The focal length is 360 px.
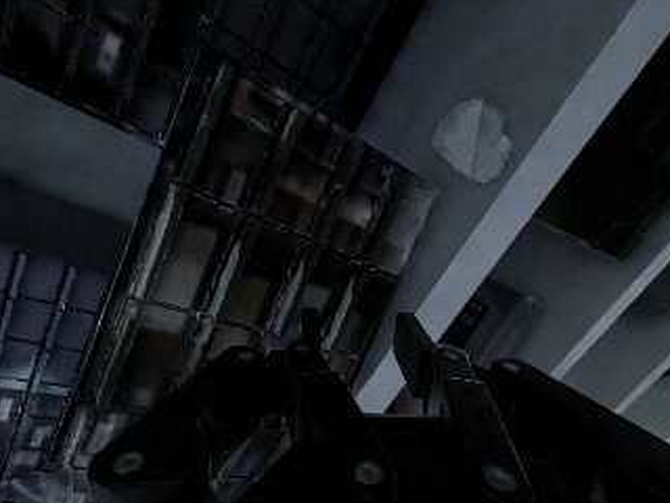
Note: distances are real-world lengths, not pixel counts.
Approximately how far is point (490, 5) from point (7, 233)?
520 millimetres

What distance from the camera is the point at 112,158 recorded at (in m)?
0.516

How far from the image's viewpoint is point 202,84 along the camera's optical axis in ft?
0.659

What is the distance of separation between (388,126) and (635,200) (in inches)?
9.63

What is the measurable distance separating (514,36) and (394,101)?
13.3cm

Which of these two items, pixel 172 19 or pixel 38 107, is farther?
pixel 38 107

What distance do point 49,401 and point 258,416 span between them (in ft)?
1.707

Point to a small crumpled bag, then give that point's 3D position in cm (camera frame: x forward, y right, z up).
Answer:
(463, 128), at (29.3, 9.7, 9.1)

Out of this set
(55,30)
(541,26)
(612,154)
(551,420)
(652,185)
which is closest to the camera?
(551,420)

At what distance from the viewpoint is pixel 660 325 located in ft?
1.678

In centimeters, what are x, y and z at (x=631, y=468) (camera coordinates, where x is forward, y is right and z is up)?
(7.9, 6.5, -4.9)

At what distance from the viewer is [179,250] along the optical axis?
20.6 centimetres

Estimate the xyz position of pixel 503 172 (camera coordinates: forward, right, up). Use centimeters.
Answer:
(25.1, 10.9, 4.9)

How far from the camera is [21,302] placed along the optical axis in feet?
1.278

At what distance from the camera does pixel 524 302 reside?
0.432m

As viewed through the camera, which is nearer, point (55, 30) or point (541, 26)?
point (541, 26)

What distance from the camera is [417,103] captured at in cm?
36.6

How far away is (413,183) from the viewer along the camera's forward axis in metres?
0.273
